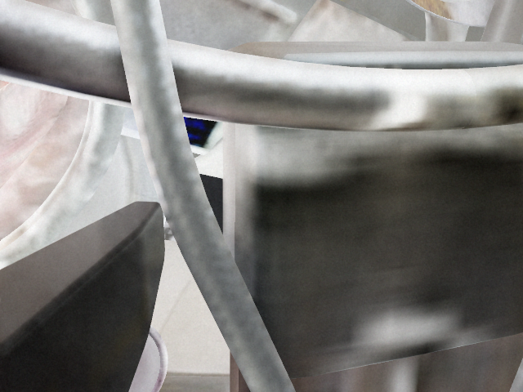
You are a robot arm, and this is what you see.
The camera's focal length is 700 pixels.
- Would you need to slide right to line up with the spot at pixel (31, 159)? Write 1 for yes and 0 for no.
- 0
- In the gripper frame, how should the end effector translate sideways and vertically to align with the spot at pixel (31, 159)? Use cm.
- left 10.2 cm / down 3.4 cm
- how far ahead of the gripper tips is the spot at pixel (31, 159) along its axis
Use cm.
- about 11.2 cm
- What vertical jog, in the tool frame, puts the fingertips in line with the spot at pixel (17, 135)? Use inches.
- down 0.7 in
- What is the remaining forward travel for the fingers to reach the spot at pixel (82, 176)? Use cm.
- about 11.3 cm
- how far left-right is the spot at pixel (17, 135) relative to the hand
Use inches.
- left 3.8 in
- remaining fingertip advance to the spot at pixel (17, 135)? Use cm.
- about 9.4 cm
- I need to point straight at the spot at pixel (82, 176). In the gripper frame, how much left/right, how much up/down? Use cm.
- left 8.6 cm / down 4.0 cm
